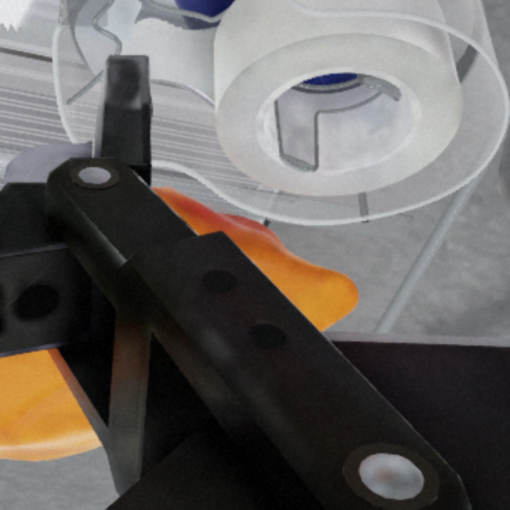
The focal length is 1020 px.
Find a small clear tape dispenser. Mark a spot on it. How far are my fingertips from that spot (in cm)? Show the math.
Where the fingertips would meet: pixel (325, 104), depth ~ 17.3 cm
Small clear tape dispenser: pixel (208, 81), depth ~ 20.1 cm
Forward = object depth - fingertip depth = 20.1 - 17.3 = 2.8 cm
Right of the fingertips ~ -1.8 cm
Down from the fingertips ~ -0.6 cm
Total distance = sqrt(forward**2 + right**2 + down**2) = sqrt(2.8**2 + (-1.8)**2 + (-0.6)**2) = 3.4 cm
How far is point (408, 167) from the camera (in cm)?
19.0
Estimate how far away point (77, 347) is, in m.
0.128
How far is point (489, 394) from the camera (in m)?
0.095
